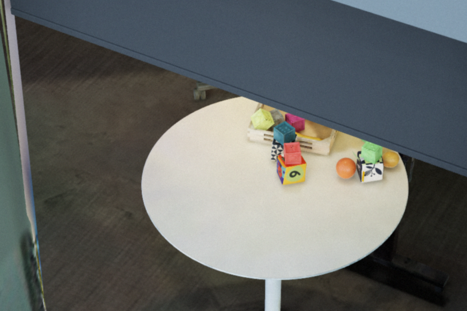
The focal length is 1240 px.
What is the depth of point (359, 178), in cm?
425.7
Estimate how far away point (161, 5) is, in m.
2.894
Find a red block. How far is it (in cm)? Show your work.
Pixel: (294, 148)
Edge pixels: (291, 142), (293, 164)
Size in pixels = sqrt((293 - 291)^2 + (164 - 142)^2) = 22 px
Physical size ≈ 7.5 cm
Distance = focal length * physical size / size in pixels = 1240 * 7.5 / 22 = 422.7 cm
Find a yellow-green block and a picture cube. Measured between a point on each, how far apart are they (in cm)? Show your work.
Yellow-green block: pixel (258, 122), depth ≈ 436.7 cm
Picture cube: pixel (288, 173), depth ≈ 419.6 cm
Difference across the image ≈ 19.7 cm
Depth difference = 436.7 - 419.6 = 17.1 cm
Straight-line distance = sqrt(difference across the image^2 + depth difference^2) = sqrt(19.7^2 + 17.1^2) = 26.1 cm
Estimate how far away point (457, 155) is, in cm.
271.9
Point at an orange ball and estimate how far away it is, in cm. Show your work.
Pixel: (343, 167)
Edge pixels: (335, 168), (356, 168)
Size in pixels = 356 - 335 = 21 px
Physical size ≈ 6.9 cm
Distance = focal length * physical size / size in pixels = 1240 * 6.9 / 21 = 407.4 cm
